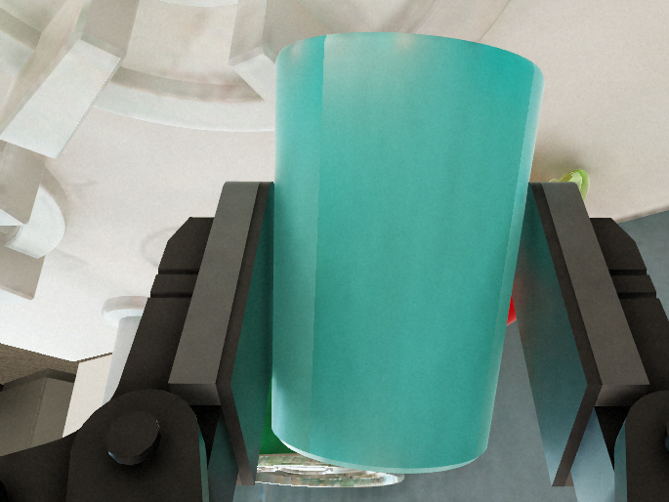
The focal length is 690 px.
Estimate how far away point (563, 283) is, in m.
0.083
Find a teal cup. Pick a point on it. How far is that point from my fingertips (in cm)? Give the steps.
Where the fingertips would meet: at (398, 251), depth ~ 10.3 cm
Teal cup: at (376, 209), depth ~ 8.6 cm
Forward = object depth - fingertip depth = 8.6 - 10.3 = -1.7 cm
Right of the fingertips ~ -0.3 cm
Down from the fingertips ~ -0.6 cm
Distance = sqrt(forward**2 + right**2 + down**2) = sqrt((-1.7)**2 + (-0.3)**2 + (-0.6)**2) = 1.8 cm
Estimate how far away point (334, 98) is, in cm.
8.8
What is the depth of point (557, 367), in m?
0.084
